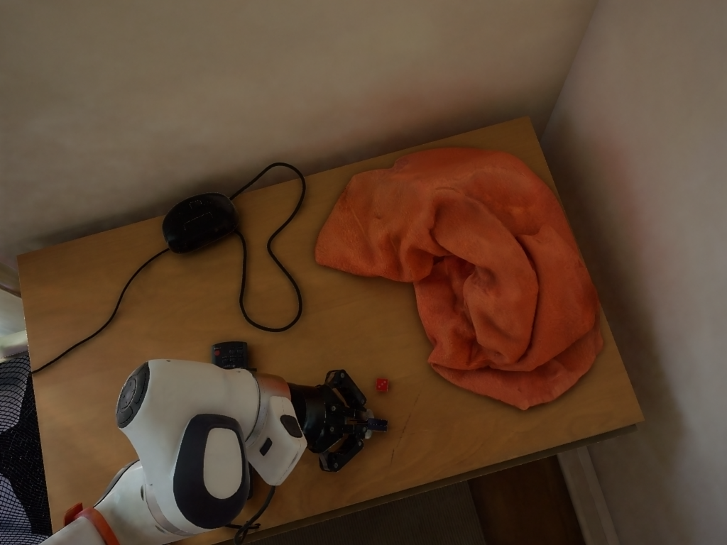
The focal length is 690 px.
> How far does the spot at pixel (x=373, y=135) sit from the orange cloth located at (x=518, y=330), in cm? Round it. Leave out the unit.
38
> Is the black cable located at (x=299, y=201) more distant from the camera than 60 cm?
Yes
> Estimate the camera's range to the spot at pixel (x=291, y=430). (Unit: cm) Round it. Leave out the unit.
75
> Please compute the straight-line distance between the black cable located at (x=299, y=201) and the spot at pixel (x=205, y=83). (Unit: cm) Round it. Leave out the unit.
26
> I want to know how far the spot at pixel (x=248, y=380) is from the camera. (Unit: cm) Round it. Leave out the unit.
77
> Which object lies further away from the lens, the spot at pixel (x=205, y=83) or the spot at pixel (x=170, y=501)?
spot at pixel (x=205, y=83)
